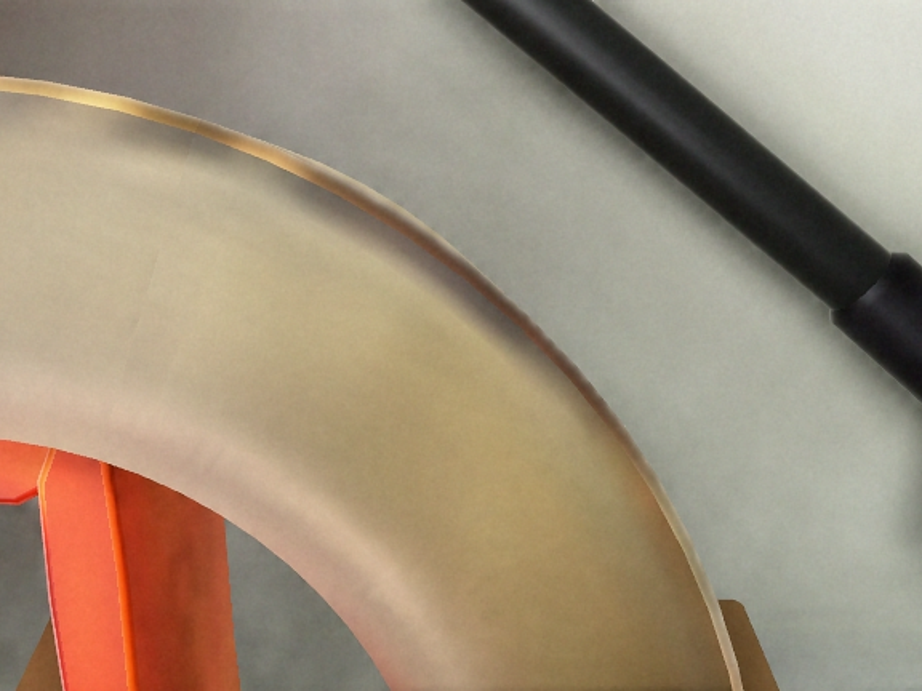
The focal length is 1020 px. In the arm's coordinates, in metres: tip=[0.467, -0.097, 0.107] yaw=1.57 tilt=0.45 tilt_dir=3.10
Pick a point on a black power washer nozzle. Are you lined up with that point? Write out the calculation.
Black power washer nozzle: pixel (911, 351)
Where the gripper would land: (403, 454)
Error right in the picture ≈ 0.078 m
Error up in the picture ≈ 0.022 m
Picture right, in the arm's axes = (cos(yaw), sin(yaw)) = (cos(1.57), sin(1.57)) = (0.001, 1.000)
Picture up, in the arm's axes = (-sin(yaw), cos(yaw)) = (-1.000, 0.001)
Move = error right * picture right + error up * picture up = 0.078 * (0.001, 1.000) + 0.022 * (-1.000, 0.001) = (-0.022, 0.078) m
Target = tip + move = (0.467, -0.097) + (-0.022, 0.078) = (0.445, -0.019) m
Length of the move = sqrt((-0.022)^2 + 0.078^2) = 0.081 m
Lined up (within 0.02 m)? 0.081 >= 0.02, so no
